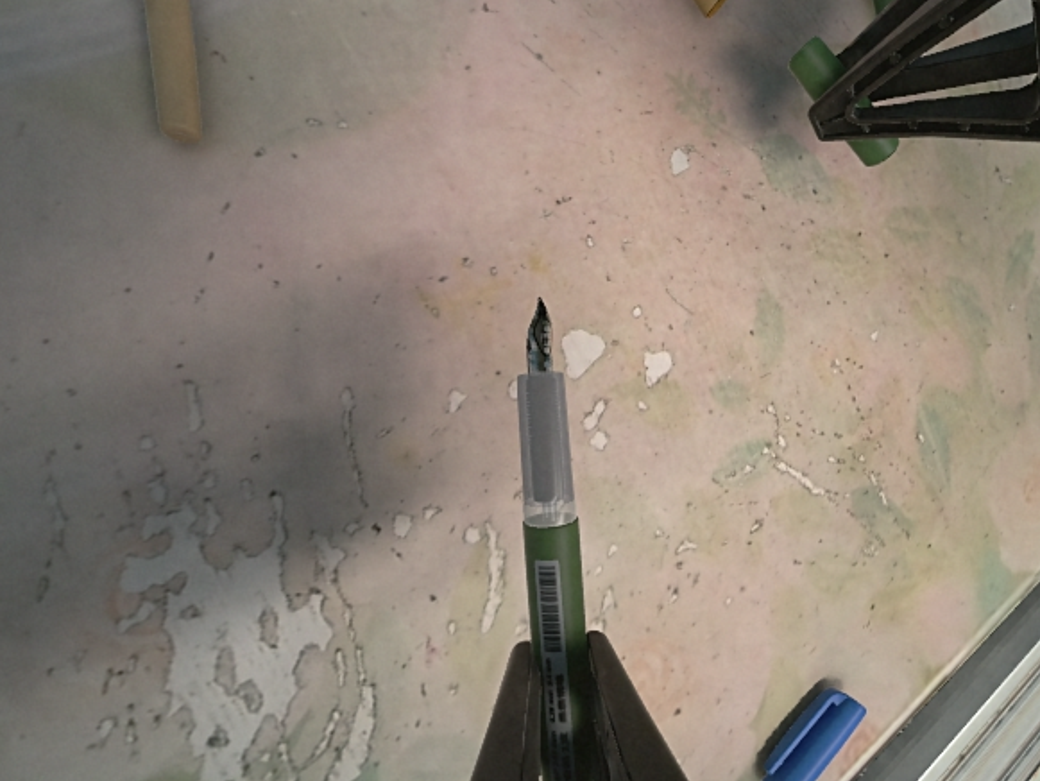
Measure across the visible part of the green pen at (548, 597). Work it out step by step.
Real span ≈ 1.1 cm
Endpoints: (528, 599), (583, 595)
Span in the image = √((583 − 528)² + (599 − 595)²) = 55 px
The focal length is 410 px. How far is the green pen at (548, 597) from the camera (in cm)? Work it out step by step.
Distance = focal length × real span ÷ span in the image = 410 × 1.1 ÷ 55 = 8.2 cm
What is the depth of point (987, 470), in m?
0.237
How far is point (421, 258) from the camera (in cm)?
15.5
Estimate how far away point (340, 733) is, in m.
0.141
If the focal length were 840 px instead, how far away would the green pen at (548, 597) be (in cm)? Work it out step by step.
Distance = focal length × real span ÷ span in the image = 840 × 1.1 ÷ 55 = 16.8 cm
